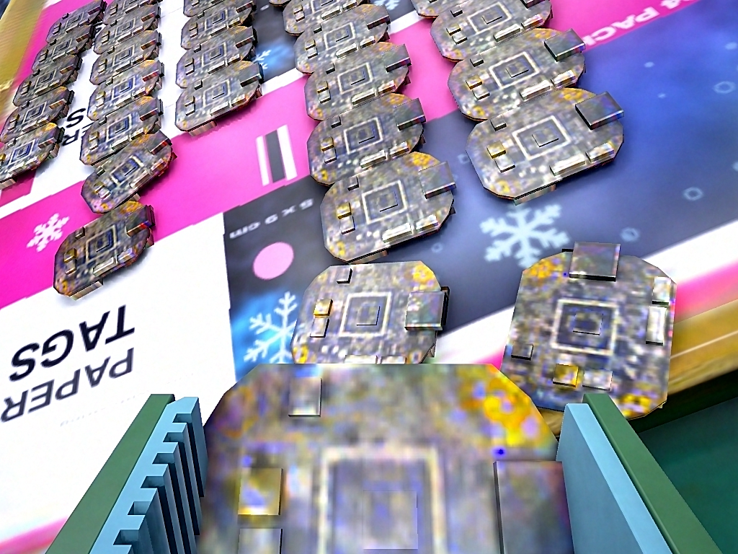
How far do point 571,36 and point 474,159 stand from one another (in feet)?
0.25

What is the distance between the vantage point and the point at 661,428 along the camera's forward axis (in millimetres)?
196

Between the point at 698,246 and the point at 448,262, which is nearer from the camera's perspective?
the point at 698,246

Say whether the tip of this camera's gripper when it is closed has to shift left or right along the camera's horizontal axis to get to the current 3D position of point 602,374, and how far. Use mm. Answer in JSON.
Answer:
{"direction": "right", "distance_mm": 68}

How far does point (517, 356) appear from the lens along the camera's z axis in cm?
18.2

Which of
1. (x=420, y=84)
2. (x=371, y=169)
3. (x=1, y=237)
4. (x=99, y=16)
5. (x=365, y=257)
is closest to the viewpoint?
(x=365, y=257)

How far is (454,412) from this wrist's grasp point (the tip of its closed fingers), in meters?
0.01

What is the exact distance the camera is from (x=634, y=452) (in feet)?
0.24

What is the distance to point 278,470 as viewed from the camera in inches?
3.41

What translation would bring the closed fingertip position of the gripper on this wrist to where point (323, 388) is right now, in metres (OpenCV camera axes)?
(-0.009, -0.010, 0.005)

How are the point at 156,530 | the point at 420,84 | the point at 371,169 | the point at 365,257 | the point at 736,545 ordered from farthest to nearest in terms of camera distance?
1. the point at 420,84
2. the point at 371,169
3. the point at 365,257
4. the point at 736,545
5. the point at 156,530

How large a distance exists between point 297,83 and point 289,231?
0.12 meters

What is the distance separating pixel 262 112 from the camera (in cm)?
32.7

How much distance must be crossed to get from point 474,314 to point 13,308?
0.25 metres

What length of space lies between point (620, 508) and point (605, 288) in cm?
13.1

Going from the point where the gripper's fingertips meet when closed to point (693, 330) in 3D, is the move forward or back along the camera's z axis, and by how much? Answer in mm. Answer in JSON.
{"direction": "forward", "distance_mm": 85}

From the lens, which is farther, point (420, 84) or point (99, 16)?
point (99, 16)

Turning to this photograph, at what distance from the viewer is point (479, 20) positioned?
292 millimetres

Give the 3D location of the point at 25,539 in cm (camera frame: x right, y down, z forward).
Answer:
(-13.1, 10.1, 21.8)

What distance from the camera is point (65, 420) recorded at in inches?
9.69

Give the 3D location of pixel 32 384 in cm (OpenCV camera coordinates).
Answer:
(-15.7, 5.0, 26.6)

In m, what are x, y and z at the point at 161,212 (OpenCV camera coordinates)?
(-0.112, -0.035, 0.307)

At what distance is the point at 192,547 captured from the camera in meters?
0.08

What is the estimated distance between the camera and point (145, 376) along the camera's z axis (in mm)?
244

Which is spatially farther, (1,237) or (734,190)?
(1,237)

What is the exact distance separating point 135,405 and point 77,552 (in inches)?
7.54

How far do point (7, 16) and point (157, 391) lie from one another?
0.59 meters
